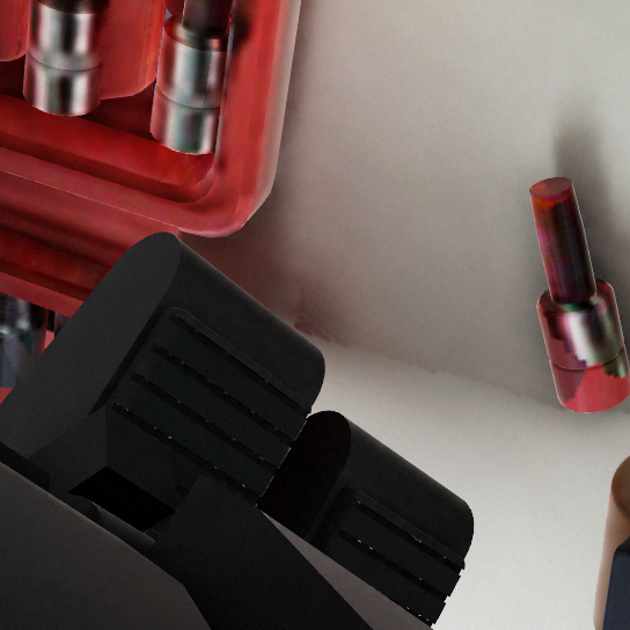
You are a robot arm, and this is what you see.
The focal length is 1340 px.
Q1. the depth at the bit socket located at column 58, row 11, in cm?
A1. Roughly 19 cm from the viewpoint.

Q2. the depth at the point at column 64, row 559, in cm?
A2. Roughly 5 cm from the viewpoint.

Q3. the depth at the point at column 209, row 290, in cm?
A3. Roughly 14 cm from the viewpoint.

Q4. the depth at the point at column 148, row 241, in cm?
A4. Roughly 14 cm from the viewpoint.

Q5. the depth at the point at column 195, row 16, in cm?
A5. Roughly 19 cm from the viewpoint.

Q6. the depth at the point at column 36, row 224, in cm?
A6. Roughly 22 cm from the viewpoint.

